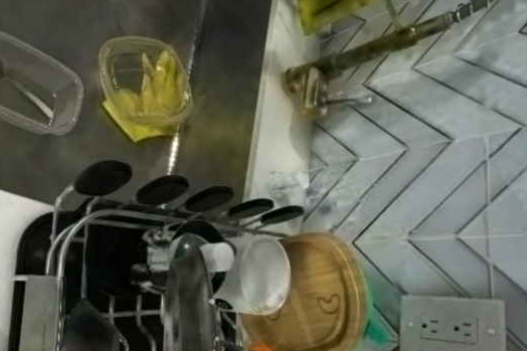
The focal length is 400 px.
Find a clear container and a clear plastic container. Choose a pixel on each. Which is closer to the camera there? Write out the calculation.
Clear container: at (135, 74), depth ≈ 76.6 cm
Clear plastic container: at (36, 68), depth ≈ 61.3 cm
Compare the depths: 61.3 < 76.6
Answer: clear plastic container
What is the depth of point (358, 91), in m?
0.733
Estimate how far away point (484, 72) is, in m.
0.584
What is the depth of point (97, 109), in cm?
71.8
